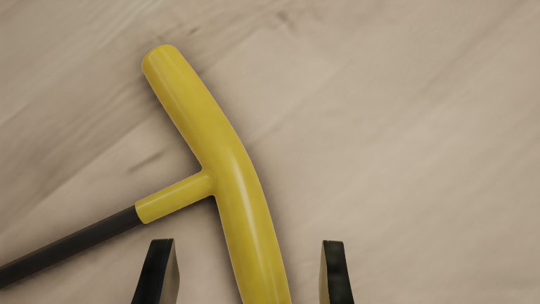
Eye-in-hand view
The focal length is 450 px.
Q: How far in the gripper's pointing direction does the yellow wrench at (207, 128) lie beyond the fingertips? Tell me briefly.
A: Estimated 5.8 cm.
Q: In order to align with the yellow wrench, should the arm translate left or right? Tell me briefly.
A: Left, as far as I can tell.
Q: Right or left: which way to slide the gripper toward the spot at (476, 92)? Tell me briefly.
A: Hmm, right.
Q: What is the depth gap between the gripper fingertips and the spot at (476, 92), along the approach direction only? Tell me briefly.
A: 8.6 cm from the fingertips.
Q: Is the gripper going to be short of the spot at (1, 300) even after moving 1 cm in the direction it points? Write 1 for yes and 0 for no.
A: 1
Q: How far off is the spot at (217, 286) from the hand's fingertips? Tell me briefly.
A: Approximately 5.5 cm.
